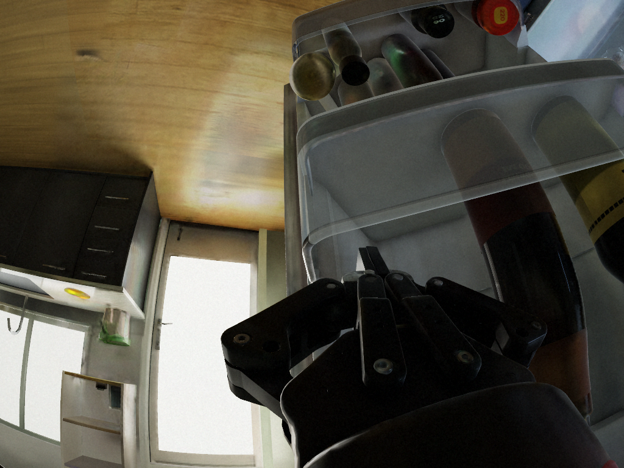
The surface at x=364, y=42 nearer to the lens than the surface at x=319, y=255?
nope
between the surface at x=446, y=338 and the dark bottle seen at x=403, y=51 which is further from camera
dark bottle seen at x=403, y=51
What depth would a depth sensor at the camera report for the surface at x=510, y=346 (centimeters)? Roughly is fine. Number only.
8
